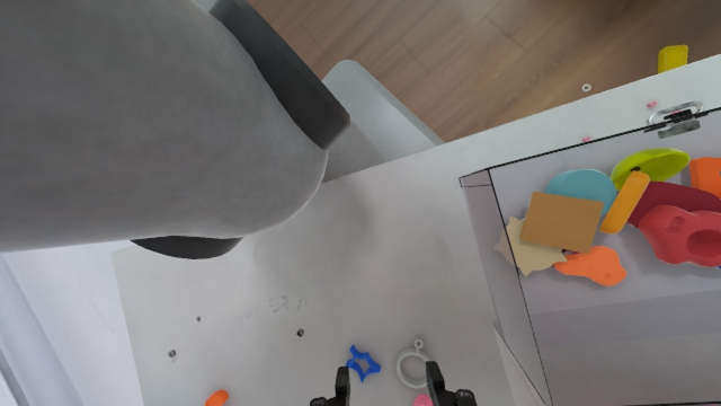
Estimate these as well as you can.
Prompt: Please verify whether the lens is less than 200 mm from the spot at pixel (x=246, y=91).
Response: yes

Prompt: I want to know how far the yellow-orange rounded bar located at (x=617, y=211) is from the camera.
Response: about 224 mm

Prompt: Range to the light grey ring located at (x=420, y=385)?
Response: about 298 mm

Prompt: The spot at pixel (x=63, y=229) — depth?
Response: about 69 mm

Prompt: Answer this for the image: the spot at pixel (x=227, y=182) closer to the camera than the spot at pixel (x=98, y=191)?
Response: no

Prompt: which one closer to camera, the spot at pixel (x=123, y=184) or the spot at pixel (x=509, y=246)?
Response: the spot at pixel (x=123, y=184)

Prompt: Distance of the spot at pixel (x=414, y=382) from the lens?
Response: about 304 mm

